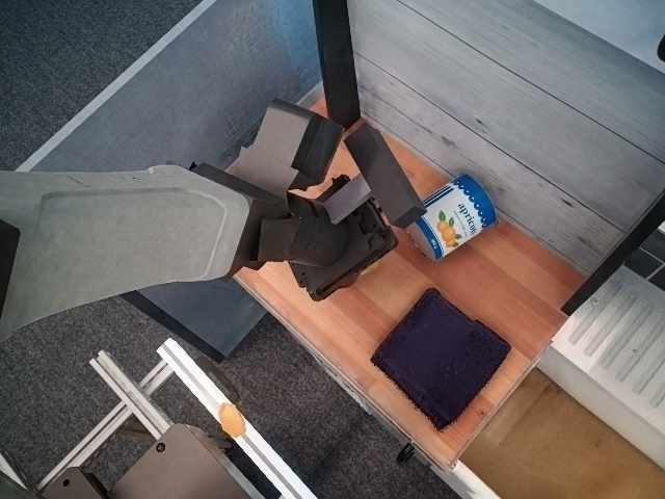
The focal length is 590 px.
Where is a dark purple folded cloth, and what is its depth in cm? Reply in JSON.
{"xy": [462, 347], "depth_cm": 59.3}
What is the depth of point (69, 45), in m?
1.53
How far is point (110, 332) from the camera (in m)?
1.22
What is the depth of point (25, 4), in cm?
160.2
